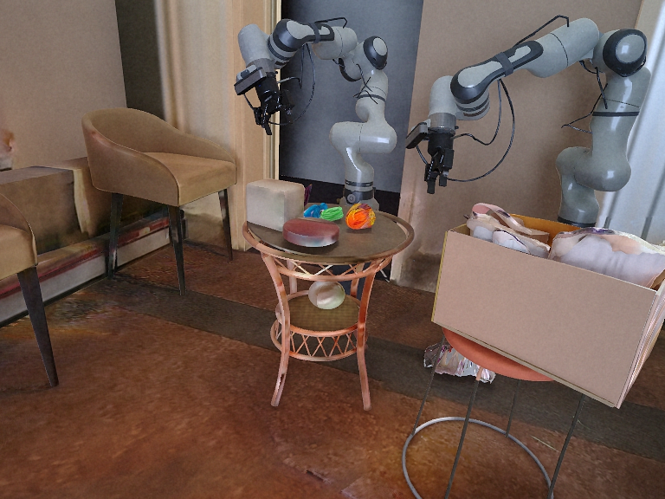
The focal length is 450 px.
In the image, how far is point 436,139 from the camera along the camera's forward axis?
131.5cm

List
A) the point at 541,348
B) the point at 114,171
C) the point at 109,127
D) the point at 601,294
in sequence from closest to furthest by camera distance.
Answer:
the point at 601,294
the point at 541,348
the point at 114,171
the point at 109,127

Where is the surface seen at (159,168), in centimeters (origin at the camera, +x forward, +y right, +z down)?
(172.6, -66.9, -31.4)

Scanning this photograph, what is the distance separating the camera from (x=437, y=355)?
115.5cm

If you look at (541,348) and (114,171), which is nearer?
(541,348)

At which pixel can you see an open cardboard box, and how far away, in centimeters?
[491, 281], 87.3 centimeters

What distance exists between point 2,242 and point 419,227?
153.3 cm

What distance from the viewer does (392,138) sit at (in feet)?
5.342

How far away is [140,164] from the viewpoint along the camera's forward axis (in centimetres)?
175.0

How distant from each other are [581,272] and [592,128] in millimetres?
770

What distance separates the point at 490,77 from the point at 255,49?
28.73 inches

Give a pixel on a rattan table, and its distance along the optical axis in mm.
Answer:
(358, 253), 1087 mm

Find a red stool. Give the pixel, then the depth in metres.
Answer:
(464,349), 0.923 metres

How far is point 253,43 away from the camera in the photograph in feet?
4.665

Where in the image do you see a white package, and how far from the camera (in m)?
[506, 240], 0.836 m

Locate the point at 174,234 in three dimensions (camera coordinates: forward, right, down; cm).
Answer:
(184.7, -65.5, -6.3)

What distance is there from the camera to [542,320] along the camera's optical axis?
0.820 meters

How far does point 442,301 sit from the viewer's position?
960mm

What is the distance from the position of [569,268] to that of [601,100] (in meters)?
0.808

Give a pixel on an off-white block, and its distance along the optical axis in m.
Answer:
(267, 212), 1.174 m

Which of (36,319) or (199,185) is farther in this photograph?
(199,185)

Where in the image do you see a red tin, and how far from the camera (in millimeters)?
(313, 236), 1057 millimeters

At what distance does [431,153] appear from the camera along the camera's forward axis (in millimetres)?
1355
